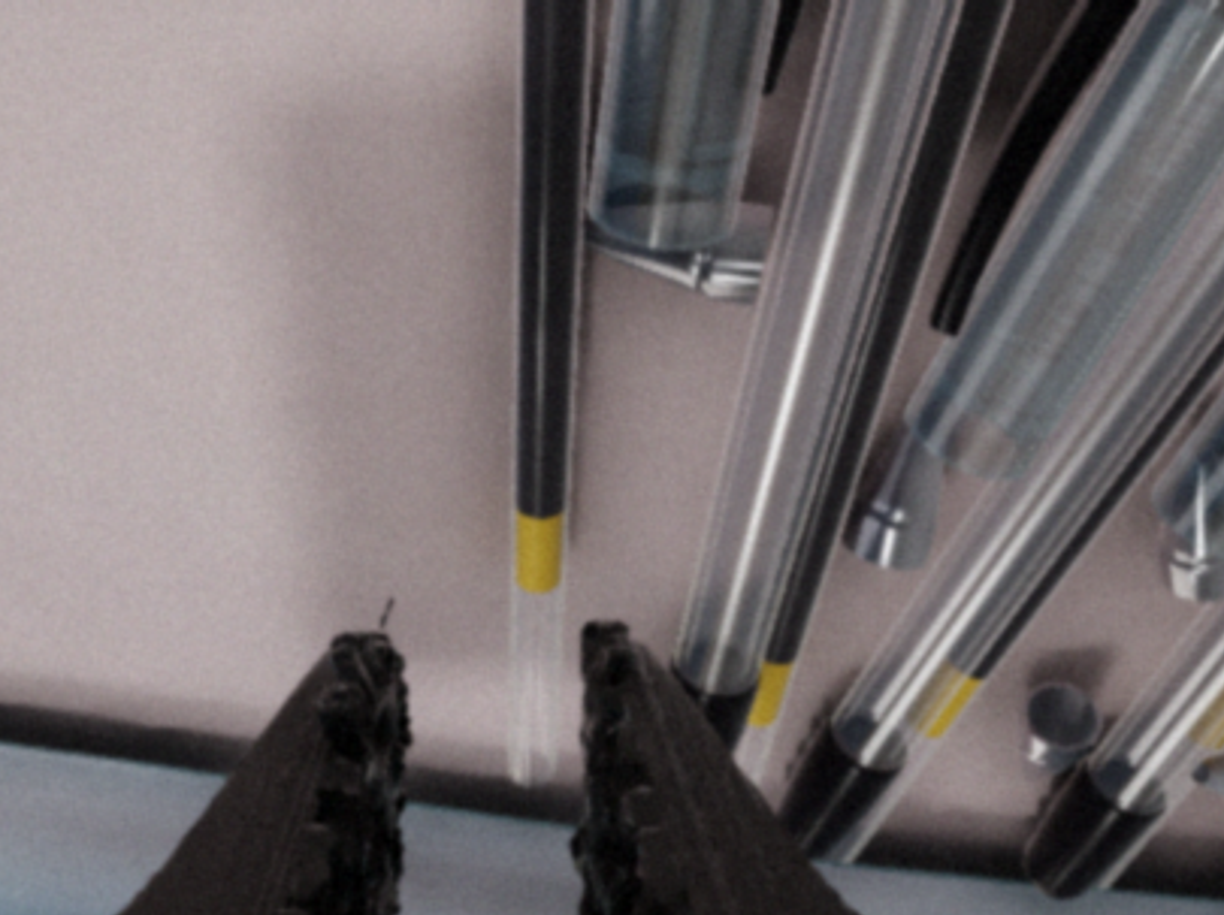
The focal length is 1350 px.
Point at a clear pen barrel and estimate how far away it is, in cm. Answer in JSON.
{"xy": [868, 152], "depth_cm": 10.1}
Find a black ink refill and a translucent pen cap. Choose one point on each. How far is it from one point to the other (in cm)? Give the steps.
Black ink refill: at (536, 729), depth ~ 14.9 cm
Translucent pen cap: at (657, 197), depth ~ 10.0 cm
Gap across the image ~ 4.9 cm
Depth gap = 14.9 - 10.0 = 4.9 cm
Total distance = sqrt(gap across the image**2 + depth gap**2) = sqrt(4.9**2 + 4.9**2) = 6.9 cm
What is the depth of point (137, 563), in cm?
14.2
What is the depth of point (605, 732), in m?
0.086
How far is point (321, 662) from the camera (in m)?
0.091
